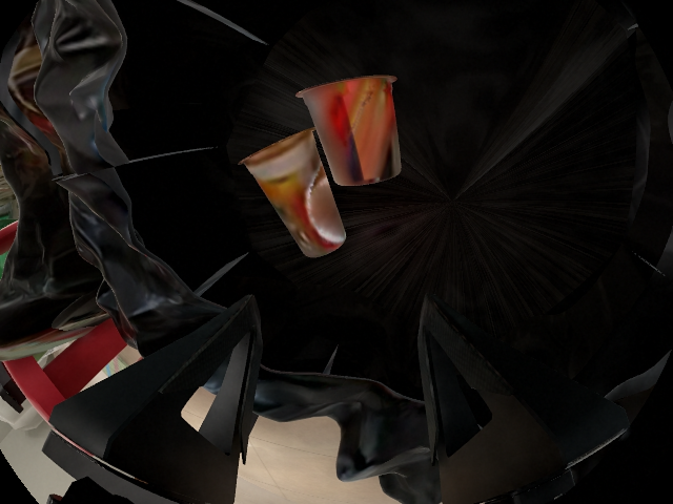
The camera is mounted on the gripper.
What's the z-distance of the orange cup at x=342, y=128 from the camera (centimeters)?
13.4
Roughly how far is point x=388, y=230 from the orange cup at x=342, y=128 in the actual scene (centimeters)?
9.4
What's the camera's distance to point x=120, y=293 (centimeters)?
14.2
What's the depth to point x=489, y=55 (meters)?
0.134
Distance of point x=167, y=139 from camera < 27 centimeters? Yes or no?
yes
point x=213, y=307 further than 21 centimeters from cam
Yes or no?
no
